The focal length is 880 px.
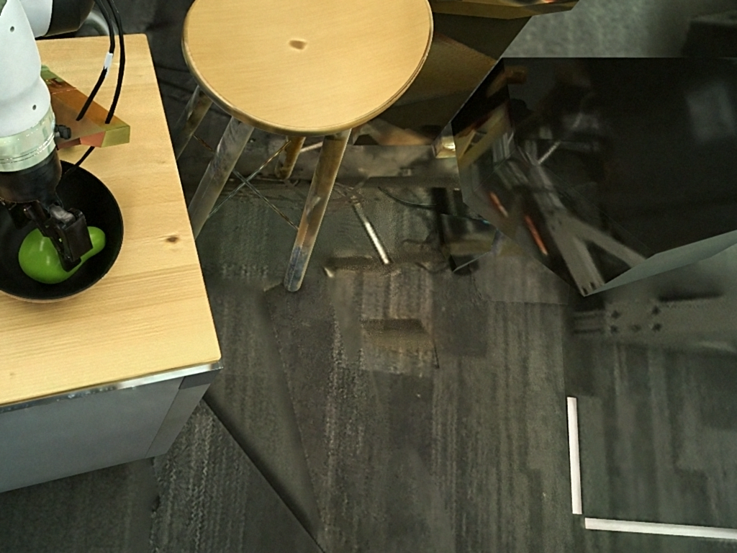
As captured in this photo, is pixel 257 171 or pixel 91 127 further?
pixel 257 171

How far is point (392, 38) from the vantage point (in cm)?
141.6

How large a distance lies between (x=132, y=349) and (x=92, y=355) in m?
0.04

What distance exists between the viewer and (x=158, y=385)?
3.535 ft

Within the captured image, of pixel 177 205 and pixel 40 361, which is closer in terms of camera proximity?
pixel 40 361

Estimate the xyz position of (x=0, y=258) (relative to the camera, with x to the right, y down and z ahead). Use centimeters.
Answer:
(-42.1, -2.0, 100.9)

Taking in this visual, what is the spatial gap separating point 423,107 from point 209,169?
2.180 ft

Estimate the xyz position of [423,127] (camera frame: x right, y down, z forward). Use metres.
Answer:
(0.133, -0.360, 2.137)

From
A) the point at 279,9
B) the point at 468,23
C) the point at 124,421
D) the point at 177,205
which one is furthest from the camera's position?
the point at 468,23

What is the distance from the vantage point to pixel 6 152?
2.663ft

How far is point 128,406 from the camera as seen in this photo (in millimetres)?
1151

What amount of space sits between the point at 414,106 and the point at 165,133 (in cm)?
99.1

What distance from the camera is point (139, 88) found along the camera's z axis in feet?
3.74

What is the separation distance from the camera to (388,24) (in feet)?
4.66

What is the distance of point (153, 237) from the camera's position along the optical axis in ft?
3.54

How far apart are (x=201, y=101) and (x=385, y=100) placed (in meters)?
0.47

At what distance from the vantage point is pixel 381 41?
1412mm
